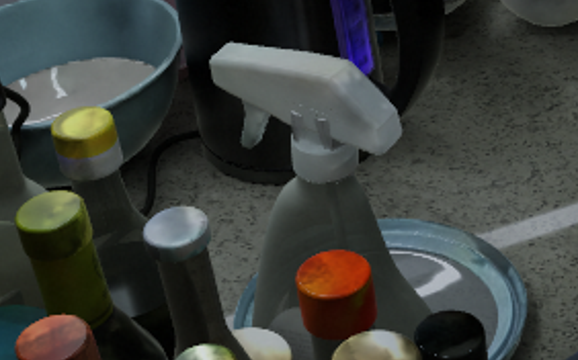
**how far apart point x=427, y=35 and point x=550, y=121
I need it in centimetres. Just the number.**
16.7

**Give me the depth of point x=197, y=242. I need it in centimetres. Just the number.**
51.5

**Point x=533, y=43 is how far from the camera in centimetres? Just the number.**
110.9

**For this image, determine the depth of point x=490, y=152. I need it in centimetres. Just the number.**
98.6

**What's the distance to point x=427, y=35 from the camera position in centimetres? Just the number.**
89.4

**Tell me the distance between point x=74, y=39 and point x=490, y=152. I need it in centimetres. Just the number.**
37.5

